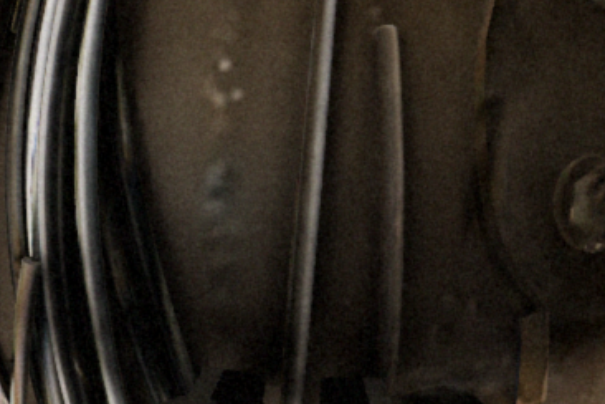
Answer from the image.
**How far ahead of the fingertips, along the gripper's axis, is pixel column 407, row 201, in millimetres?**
~12 millimeters.

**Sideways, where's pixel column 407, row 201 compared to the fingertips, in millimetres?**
Right by 30 millimeters.

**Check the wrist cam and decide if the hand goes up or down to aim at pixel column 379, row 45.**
Up.

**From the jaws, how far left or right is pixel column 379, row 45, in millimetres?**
Right by 22 millimeters.

